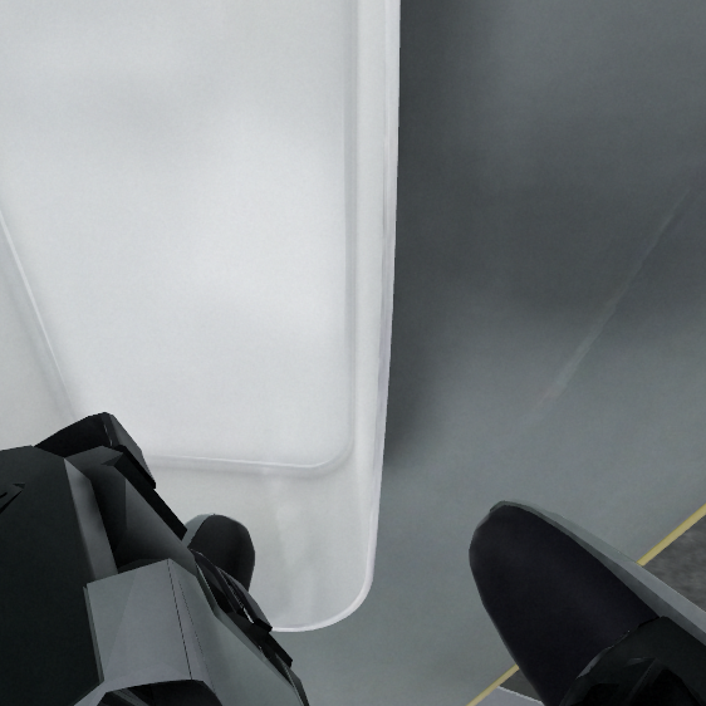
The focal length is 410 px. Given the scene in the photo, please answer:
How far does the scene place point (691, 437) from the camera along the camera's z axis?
212 millimetres

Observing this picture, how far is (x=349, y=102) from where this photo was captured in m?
0.166

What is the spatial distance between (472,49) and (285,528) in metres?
0.226

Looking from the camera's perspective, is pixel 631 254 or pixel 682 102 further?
pixel 631 254

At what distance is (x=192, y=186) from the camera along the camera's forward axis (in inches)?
7.33

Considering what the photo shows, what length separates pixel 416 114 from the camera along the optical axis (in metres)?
0.168

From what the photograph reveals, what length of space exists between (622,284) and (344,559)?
0.176 meters

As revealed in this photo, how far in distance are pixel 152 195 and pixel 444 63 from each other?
13.4cm

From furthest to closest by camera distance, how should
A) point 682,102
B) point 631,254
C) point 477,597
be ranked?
point 477,597
point 631,254
point 682,102

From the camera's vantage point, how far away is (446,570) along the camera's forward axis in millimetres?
273

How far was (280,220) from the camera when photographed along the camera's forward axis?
18.8cm

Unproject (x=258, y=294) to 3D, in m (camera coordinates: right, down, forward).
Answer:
(-0.046, -0.027, 0.203)

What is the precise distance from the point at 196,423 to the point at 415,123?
19.2 cm

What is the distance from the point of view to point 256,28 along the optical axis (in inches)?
6.34

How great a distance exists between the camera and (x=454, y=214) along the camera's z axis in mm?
181

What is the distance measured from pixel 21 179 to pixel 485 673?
1.482ft

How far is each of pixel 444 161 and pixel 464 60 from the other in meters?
0.033

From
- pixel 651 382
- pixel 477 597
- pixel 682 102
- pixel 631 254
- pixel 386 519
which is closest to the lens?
pixel 682 102

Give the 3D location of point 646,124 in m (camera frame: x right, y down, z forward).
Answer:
(0.112, -0.086, 0.162)

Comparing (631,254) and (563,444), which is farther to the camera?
(563,444)

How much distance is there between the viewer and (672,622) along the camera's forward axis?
6.4 centimetres

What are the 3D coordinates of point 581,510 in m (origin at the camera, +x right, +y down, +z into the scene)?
(0.138, 0.097, 0.239)
